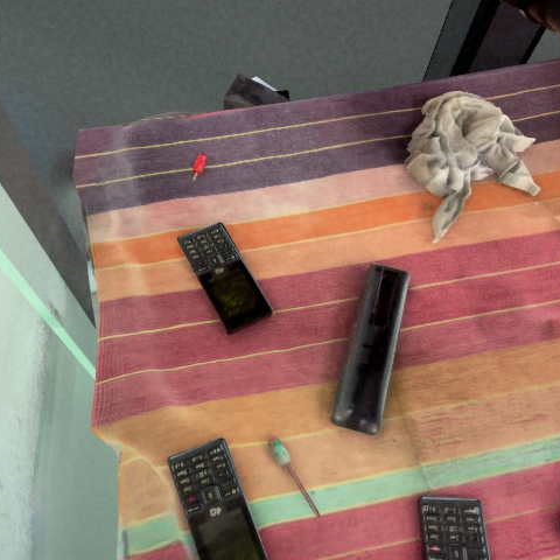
Test: the black remote width greater than 9 centimetres?

No.

Which is farther away in this picture, the black remote or the crumpled rag?

The crumpled rag.

What's the overall length of the black remote in cm? No need to be exact. Don't use digits.

Seventeen centimetres.

